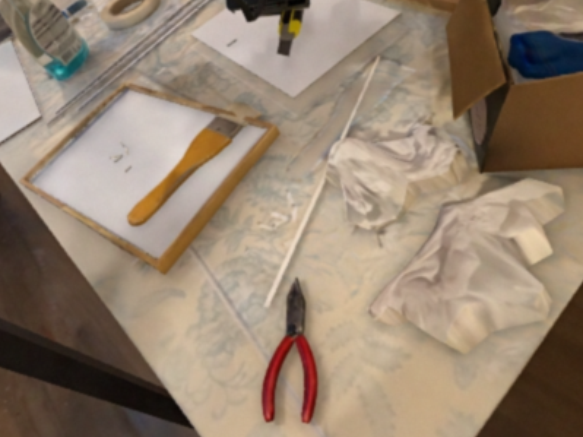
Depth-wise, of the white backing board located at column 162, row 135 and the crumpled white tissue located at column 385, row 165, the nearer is the crumpled white tissue.
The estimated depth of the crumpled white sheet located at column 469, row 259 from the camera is 306 millimeters.
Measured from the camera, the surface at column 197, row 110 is 573 millimeters away.
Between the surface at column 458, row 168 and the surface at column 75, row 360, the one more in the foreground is the surface at column 458, row 168.
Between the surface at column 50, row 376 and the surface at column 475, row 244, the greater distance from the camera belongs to the surface at column 50, row 376.
